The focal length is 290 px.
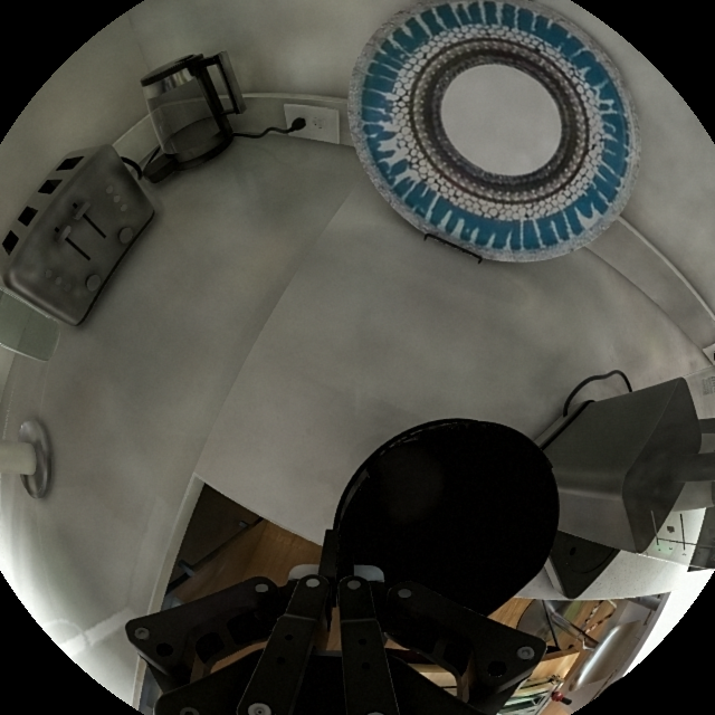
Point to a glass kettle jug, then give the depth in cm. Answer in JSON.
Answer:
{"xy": [175, 104], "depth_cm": 31.7}

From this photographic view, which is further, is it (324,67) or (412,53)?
(324,67)

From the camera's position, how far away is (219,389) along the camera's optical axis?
0.335 metres

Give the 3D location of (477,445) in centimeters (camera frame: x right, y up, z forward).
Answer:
(8.7, -6.4, 18.9)

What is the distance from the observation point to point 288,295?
0.373m

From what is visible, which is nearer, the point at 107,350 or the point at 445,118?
the point at 445,118

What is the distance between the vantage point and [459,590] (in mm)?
147

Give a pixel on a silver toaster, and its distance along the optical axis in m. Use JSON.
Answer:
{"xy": [67, 211], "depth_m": 0.234}

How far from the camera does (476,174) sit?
1.050 feet

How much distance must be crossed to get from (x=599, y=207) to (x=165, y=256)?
0.687 metres

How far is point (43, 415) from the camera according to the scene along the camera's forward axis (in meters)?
0.306

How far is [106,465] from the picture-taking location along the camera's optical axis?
0.295 meters

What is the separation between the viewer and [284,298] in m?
0.372

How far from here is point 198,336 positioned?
0.355 metres

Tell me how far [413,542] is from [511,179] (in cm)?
45.0

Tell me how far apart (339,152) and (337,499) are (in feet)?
1.957

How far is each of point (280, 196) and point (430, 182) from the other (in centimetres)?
25.2

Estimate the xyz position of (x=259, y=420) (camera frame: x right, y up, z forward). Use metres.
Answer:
(-0.117, -0.076, 0.326)

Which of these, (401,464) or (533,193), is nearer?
(401,464)
